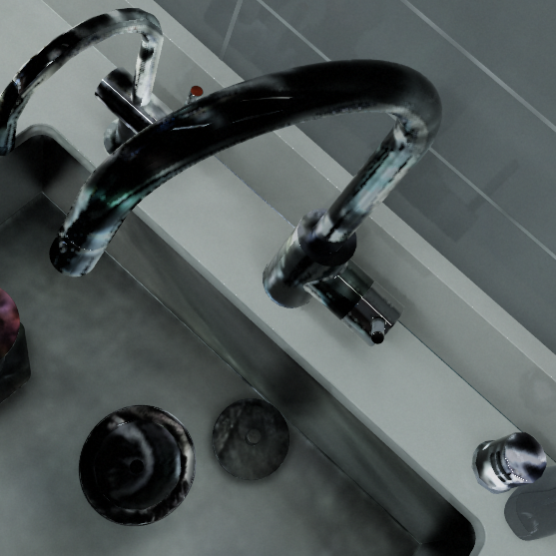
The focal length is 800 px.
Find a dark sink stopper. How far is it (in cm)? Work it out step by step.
Location: (263, 449)
Edges: (222, 467), (278, 411)
Size in the image = √((278 − 222)² + (467 − 411)²) = 79 px
True size ≈ 8.1 cm
Depth = focal length × true size / size in the image = 800 × 8.1 / 79 = 82.0 cm
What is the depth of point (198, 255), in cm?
74.0
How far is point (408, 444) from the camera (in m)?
0.717
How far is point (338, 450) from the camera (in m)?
0.825
